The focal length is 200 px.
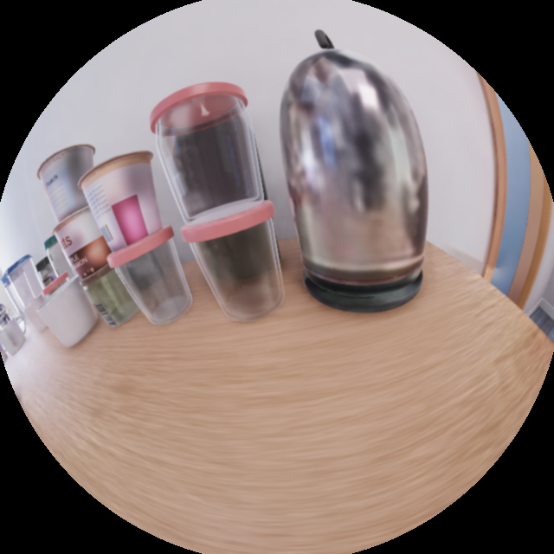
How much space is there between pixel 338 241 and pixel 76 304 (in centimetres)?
34.1

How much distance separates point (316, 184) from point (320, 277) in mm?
72

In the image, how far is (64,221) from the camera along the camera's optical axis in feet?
0.391

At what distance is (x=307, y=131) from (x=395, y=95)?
66mm

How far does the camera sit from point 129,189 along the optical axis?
0.124m

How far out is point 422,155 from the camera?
9.0 cm

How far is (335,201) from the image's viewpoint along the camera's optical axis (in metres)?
0.110

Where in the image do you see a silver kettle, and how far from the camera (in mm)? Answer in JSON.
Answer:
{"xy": [350, 106], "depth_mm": 76}

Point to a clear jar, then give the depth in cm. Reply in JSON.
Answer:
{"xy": [151, 283], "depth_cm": 15.9}

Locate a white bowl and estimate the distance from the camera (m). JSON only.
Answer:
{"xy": [77, 323], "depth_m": 0.176}

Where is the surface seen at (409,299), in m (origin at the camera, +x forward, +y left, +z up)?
(0.136, -0.108, -0.019)

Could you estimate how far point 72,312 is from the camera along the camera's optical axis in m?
0.169

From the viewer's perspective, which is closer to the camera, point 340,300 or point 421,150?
point 421,150

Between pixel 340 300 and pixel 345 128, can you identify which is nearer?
pixel 345 128

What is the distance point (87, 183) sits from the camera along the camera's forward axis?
100mm

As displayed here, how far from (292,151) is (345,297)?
115 millimetres

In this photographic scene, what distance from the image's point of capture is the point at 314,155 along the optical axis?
0.335 feet

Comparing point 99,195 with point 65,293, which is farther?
point 65,293

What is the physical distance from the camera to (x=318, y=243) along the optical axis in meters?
0.138

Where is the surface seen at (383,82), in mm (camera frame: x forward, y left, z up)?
(67, -66, 121)
